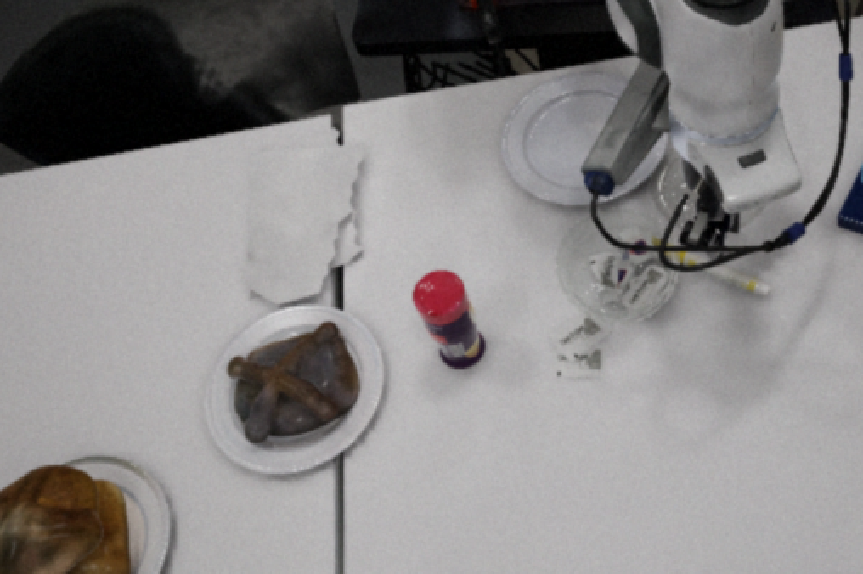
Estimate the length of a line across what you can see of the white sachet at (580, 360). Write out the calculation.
Real size ≈ 5.4 cm
Endpoints: (552, 362), (606, 359)
Size in pixels = √((606 − 552)² + (362 − 359)²) = 54 px
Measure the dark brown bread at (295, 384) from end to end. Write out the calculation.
Real size ≈ 12.7 cm
Endpoints: (234, 408), (353, 363)
Size in pixels = √((353 − 234)² + (408 − 363)²) = 127 px
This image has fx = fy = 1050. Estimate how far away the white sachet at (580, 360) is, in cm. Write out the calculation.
Distance from the camera = focal length × real size / size in pixels = 1050 × 5.4 / 54 = 105.0 cm
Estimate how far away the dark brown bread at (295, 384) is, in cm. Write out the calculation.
Distance from the camera = focal length × real size / size in pixels = 1050 × 12.7 / 127 = 105.0 cm
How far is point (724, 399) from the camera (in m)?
1.010
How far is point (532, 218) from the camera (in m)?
1.154
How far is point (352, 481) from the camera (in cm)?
102.7
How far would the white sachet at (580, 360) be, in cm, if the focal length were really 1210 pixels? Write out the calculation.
Distance from the camera = focal length × real size / size in pixels = 1210 × 5.4 / 54 = 121.0 cm
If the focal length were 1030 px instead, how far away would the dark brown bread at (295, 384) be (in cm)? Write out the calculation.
Distance from the camera = focal length × real size / size in pixels = 1030 × 12.7 / 127 = 103.0 cm
